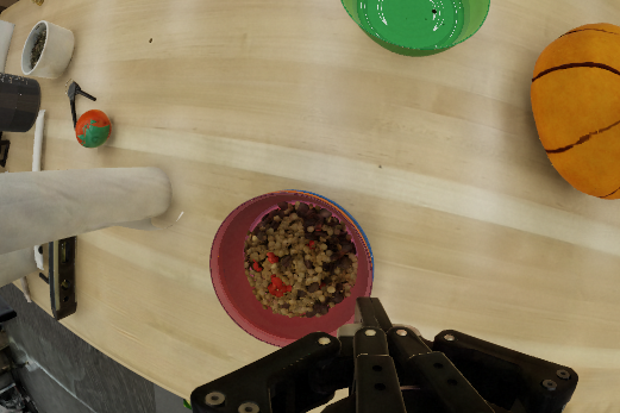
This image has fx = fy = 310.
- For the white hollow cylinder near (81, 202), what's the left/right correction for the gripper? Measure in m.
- Maybe 0.195 metres left.
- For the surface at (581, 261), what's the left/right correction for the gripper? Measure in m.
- Maybe 0.231 metres right.
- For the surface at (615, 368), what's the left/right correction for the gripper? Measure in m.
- Maybe 0.339 metres right.
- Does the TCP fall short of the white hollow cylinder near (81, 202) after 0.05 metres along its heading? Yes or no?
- No.
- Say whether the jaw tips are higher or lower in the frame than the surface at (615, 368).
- In the frame, the jaw tips appear higher than the surface at (615, 368).
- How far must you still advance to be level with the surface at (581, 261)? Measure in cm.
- Still 6.3 centimetres.
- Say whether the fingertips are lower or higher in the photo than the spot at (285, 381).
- In the photo, the fingertips appear higher than the spot at (285, 381).
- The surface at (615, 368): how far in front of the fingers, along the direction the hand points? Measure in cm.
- Looks like 3.8 centimetres.
